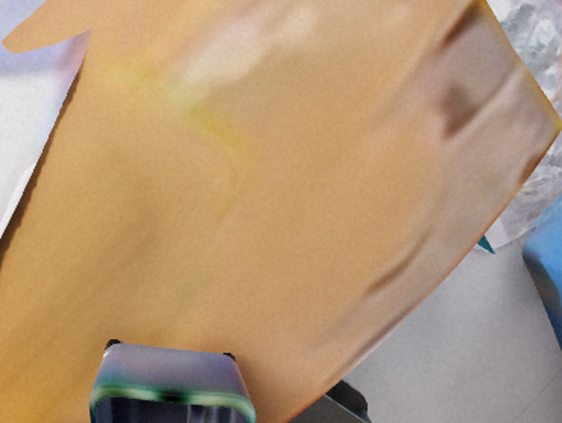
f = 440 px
What's the camera depth reading for pixel (41, 82)? Round it. Write numbers in words.
eleven centimetres
For this photo, is pixel (116, 370) or pixel (517, 0) closer to the camera?
pixel (116, 370)
Would you say pixel (348, 414) lies more than 40 centimetres from where the camera is? (yes/no)
yes
Estimate how far from the lens pixel (163, 382) is. Round it. Write numbers in words.
eleven centimetres
How far back from the lens is pixel (533, 177)? Round it. Write numbers in words.
one hundred one centimetres
